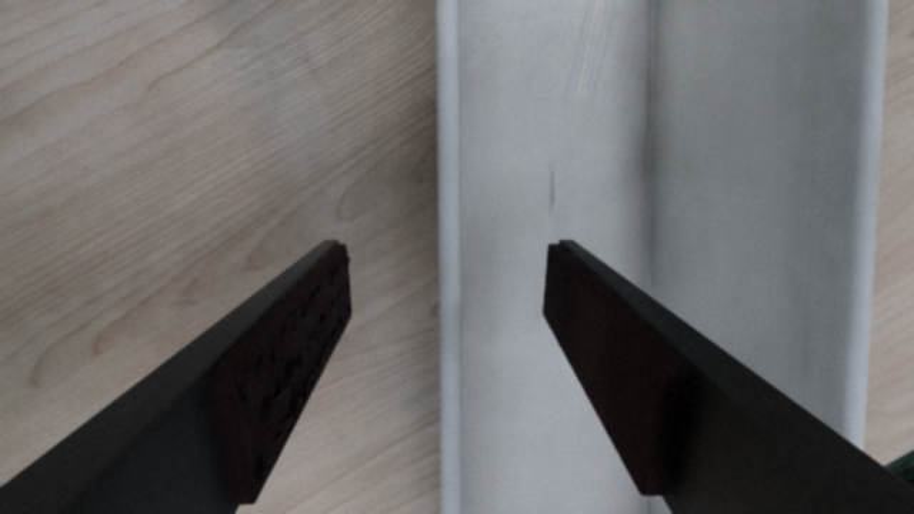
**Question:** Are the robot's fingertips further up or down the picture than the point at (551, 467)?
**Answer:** up

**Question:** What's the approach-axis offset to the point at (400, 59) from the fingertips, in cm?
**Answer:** 11.3 cm

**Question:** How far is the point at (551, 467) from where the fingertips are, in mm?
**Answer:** 134 mm

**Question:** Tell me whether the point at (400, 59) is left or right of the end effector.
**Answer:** left

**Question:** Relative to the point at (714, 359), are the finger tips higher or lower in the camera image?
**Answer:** higher

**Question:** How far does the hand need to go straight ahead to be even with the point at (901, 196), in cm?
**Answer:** 9.9 cm

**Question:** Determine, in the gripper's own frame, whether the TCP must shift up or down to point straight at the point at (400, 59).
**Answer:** up

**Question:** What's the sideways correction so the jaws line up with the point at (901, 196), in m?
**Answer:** 0.230 m to the right

